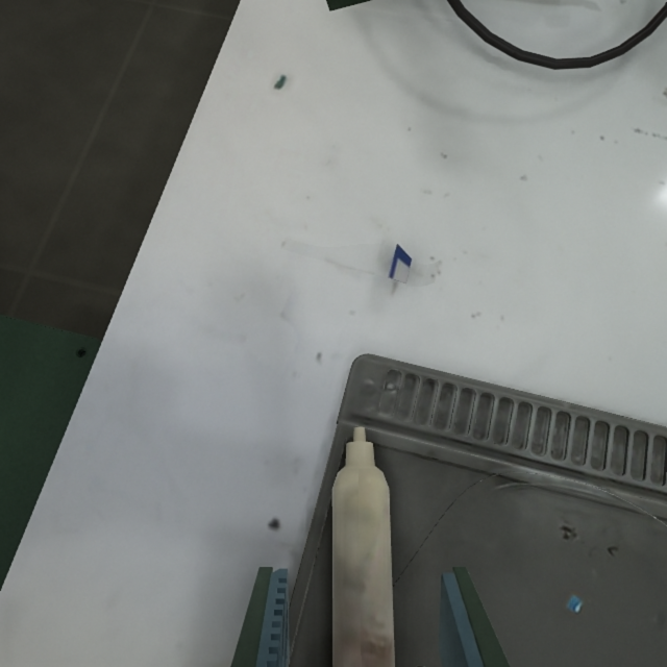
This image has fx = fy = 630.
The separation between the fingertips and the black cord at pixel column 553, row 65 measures 20.6 cm.
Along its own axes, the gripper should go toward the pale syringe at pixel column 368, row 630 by 0.2 cm right and 1.3 cm down.
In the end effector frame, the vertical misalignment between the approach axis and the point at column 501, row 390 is 3.9 cm up.
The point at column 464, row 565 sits 4.8 cm from the gripper's fingertips.
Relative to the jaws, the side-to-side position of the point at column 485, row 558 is 4.0 cm right.
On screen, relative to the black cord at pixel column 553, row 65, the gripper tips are lower.
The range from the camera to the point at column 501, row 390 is 21.2 cm.
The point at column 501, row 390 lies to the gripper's right.
